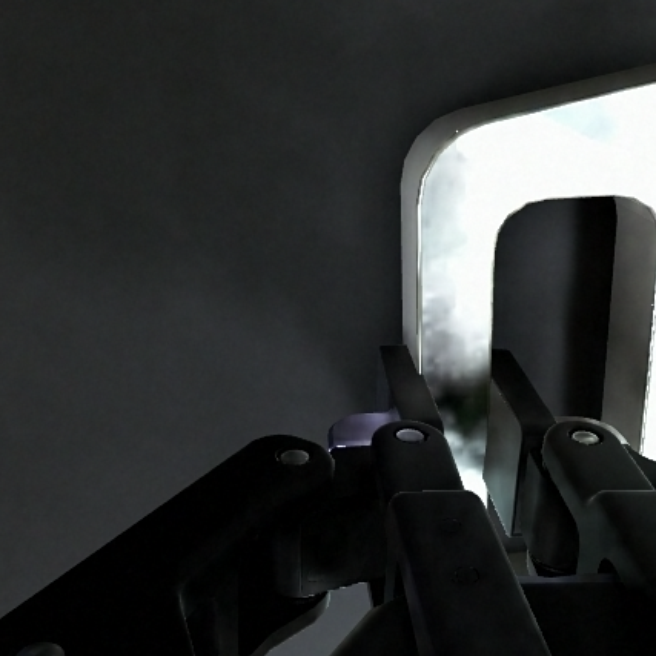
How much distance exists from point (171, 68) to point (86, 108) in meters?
0.018

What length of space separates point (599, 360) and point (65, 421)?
4.58 inches

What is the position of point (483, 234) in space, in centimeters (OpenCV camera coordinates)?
(2.7, -1.7, 14.6)

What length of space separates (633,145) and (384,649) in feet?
0.318

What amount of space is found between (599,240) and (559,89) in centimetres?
3.4

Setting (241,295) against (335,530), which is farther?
(241,295)

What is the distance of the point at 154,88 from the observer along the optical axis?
0.507 feet

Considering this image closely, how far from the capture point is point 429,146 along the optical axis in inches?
5.77

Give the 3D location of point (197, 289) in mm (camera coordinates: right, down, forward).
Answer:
(-27, -8, 169)

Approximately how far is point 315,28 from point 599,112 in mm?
53

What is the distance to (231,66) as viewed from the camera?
15.4 cm

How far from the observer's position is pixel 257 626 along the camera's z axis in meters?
0.120

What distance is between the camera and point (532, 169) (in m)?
0.143

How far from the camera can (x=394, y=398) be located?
14.7 cm

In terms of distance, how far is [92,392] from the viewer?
176 mm

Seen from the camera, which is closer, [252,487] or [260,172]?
[252,487]

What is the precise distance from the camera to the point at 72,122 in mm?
156

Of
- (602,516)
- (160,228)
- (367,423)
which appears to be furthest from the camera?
(160,228)

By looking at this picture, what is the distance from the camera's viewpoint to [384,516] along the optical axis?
11.2 centimetres

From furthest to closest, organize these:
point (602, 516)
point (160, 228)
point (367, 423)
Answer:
point (160, 228) → point (367, 423) → point (602, 516)

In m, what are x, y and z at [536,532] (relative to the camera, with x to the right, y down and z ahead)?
(0.034, 0.033, 0.133)

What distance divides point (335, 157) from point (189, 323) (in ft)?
0.148

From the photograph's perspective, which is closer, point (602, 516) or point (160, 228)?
point (602, 516)
